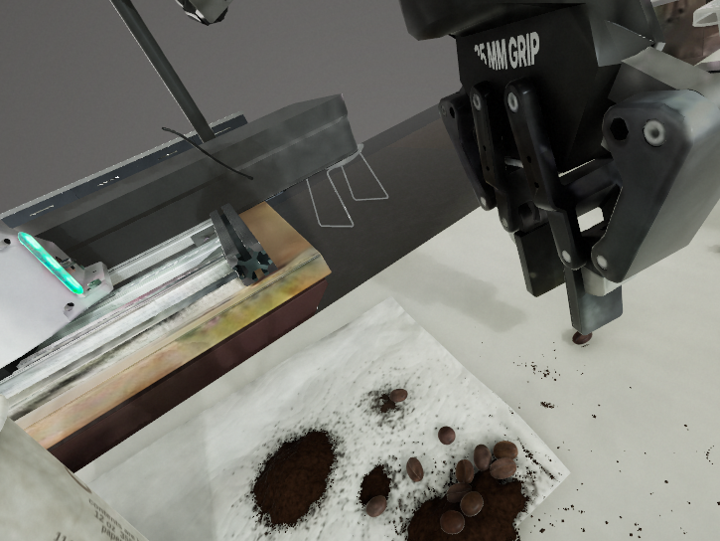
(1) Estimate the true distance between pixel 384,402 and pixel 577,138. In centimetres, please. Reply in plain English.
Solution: Measured point to point, pixel 384,402 and pixel 577,138 are 16.1 centimetres apart.
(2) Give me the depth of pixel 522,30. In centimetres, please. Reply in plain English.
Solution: The distance between the camera and pixel 522,30 comes out to 10.0 centimetres.
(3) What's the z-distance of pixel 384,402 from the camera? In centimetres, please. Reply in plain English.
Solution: From where the picture was taken, pixel 384,402 is about 20.5 centimetres away.
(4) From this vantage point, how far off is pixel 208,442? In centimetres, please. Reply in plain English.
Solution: Pixel 208,442 has a depth from the camera of 24.5 centimetres.
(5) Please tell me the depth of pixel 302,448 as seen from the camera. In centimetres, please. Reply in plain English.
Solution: The z-distance from the camera to pixel 302,448 is 19.5 centimetres.
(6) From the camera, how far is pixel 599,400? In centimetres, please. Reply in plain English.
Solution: From the viewpoint of this photo, pixel 599,400 is 14.9 centimetres away.
